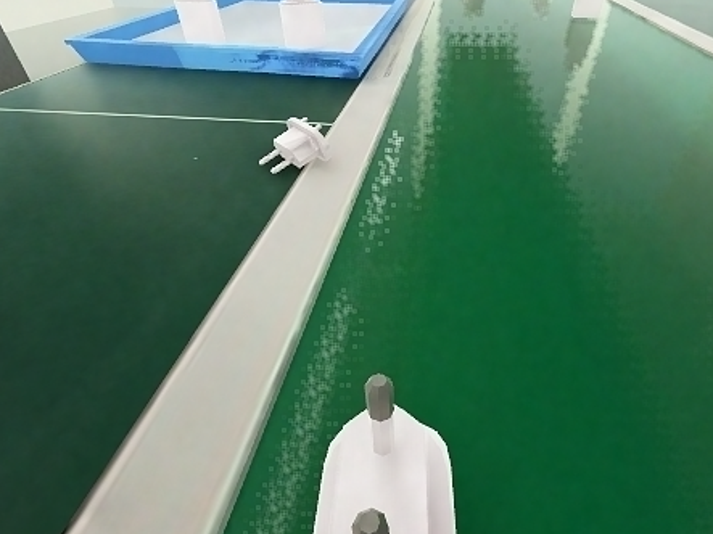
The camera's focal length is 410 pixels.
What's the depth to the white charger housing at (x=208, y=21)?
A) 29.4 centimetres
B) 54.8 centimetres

B

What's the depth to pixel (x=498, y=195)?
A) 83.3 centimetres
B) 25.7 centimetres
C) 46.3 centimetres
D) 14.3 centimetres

B

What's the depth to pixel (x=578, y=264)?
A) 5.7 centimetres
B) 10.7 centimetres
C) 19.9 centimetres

C

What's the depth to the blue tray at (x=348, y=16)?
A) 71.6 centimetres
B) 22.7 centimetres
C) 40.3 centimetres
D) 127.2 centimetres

A

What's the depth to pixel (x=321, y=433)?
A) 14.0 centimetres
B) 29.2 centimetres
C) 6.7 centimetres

A

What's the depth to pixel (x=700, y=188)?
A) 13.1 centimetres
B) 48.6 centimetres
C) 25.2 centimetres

C

